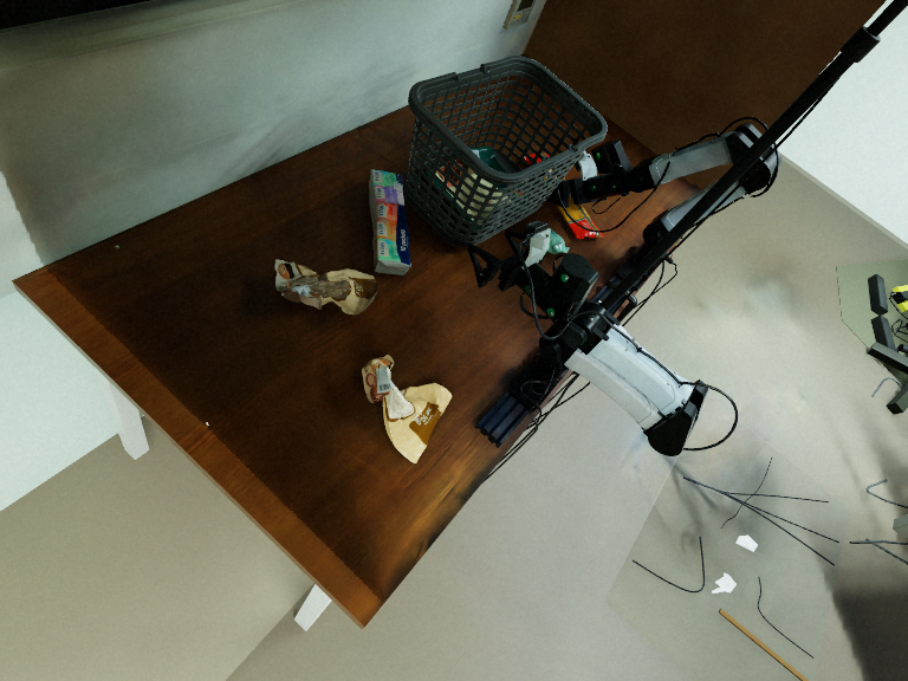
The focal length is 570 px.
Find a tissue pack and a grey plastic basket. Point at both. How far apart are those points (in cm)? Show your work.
Tissue pack: pixel (384, 225), depth ~ 121.6 cm
Grey plastic basket: pixel (564, 96), depth ~ 134.6 cm
Difference in the image plane ~ 52.8 cm
Depth difference = 134.6 - 121.6 = 13.0 cm
Total distance = sqrt(difference in the image plane**2 + depth difference**2) = sqrt(52.8**2 + 13.0**2) = 54.4 cm
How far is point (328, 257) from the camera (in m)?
1.198
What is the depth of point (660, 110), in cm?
178.3
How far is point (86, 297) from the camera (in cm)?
98.2
